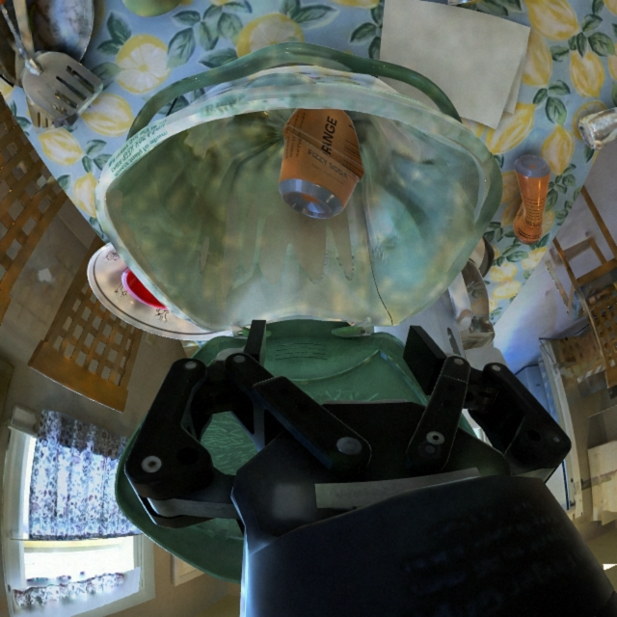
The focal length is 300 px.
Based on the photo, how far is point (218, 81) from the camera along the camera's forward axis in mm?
207

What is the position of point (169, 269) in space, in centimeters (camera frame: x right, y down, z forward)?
(-12.4, -3.5, 24.7)

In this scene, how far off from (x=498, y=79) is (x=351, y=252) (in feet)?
0.96

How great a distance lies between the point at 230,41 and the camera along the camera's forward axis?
0.22 m

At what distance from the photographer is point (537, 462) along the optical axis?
7.1cm

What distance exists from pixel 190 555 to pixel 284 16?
46.5 cm

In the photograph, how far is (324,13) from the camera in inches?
7.94

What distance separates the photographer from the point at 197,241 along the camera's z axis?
11.07 inches

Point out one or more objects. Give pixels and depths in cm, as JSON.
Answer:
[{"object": "slotted spatula", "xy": [43, 96], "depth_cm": 19.9}, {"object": "pale green bin", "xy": [158, 196], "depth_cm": 23.1}, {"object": "orange can", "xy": [526, 169], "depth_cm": 30.6}, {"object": "chair", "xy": [587, 288], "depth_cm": 110.6}]

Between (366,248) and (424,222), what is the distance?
7.8 cm

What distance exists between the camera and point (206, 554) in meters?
0.14

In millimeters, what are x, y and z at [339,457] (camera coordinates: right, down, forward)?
(8, 36, 67)

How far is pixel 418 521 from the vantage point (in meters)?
0.03

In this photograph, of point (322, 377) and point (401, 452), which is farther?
point (322, 377)

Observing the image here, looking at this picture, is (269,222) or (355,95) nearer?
(355,95)

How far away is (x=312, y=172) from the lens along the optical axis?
0.23 m

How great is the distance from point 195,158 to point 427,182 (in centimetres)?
22.9

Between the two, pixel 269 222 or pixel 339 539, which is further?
pixel 269 222
